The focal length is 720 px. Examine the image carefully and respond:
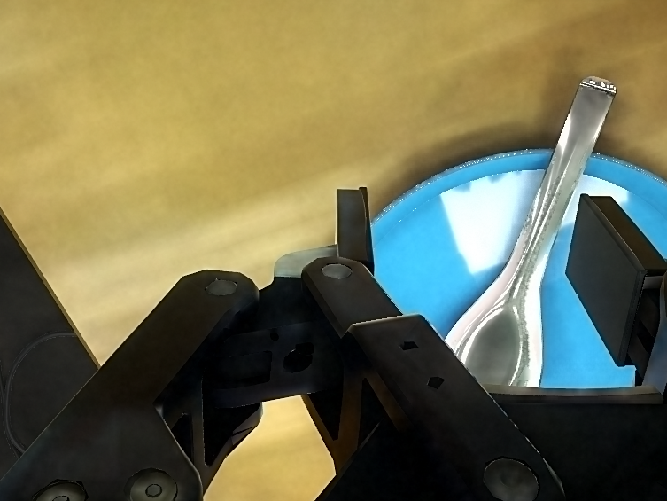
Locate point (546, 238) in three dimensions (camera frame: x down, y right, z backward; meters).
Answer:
(-0.005, 0.085, -0.286)

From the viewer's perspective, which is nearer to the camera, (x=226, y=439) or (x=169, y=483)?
(x=169, y=483)

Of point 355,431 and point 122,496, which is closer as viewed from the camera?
point 122,496

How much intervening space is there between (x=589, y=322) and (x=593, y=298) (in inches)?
6.75

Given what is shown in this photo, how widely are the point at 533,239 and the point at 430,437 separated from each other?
0.223 meters

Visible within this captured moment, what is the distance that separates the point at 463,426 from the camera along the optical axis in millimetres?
81

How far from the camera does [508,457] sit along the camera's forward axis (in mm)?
77

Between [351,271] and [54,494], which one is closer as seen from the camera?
[54,494]

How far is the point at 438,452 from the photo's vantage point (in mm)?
78

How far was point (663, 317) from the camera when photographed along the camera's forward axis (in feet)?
0.383

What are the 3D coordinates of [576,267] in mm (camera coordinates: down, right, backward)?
(4, 56, -165)

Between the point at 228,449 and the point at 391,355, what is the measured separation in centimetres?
4.0

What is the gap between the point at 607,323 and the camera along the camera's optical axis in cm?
14.5

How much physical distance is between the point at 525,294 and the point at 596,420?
21.5 centimetres

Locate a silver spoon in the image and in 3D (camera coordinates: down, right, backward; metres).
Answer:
(517, 356), at (0.046, 0.080, -0.310)

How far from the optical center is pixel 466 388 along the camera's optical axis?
0.087m

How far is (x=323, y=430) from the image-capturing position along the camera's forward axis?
12.0 centimetres

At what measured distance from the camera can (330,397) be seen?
125mm
